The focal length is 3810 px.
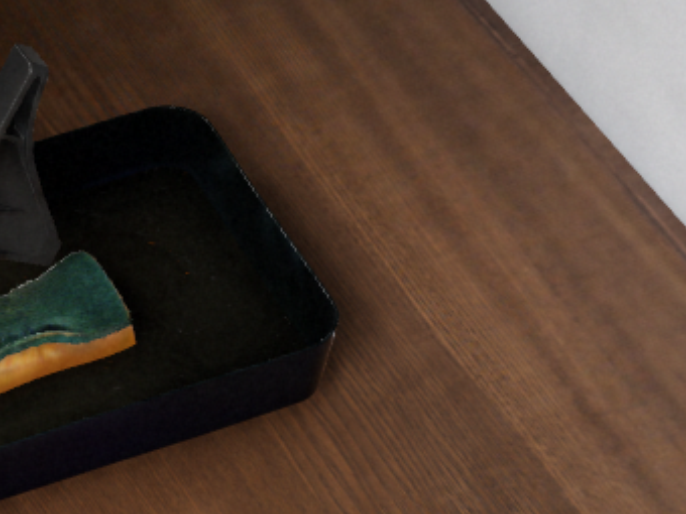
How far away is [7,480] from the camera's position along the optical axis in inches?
68.08

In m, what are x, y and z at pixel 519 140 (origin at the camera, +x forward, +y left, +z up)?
(1.936, -0.090, 0.059)

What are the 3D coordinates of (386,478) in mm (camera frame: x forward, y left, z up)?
(1762, -20, -103)

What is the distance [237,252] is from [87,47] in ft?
0.604

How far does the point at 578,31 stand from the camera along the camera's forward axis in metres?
1.931

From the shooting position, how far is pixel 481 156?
6.320 feet

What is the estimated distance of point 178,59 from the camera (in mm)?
1973

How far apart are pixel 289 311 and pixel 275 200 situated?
96 mm

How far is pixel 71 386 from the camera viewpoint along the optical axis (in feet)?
5.847

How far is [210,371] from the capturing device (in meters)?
1.792

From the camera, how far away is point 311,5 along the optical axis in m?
2.008

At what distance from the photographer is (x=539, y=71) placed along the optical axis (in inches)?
77.77

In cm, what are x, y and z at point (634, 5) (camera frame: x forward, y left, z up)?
(186.7, -14.3, 12.3)

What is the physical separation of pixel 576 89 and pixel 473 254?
13.0 centimetres

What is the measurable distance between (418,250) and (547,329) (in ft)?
0.266

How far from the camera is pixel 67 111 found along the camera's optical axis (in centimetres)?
194.0

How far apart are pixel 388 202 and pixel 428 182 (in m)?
0.026

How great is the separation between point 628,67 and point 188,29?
24.4cm
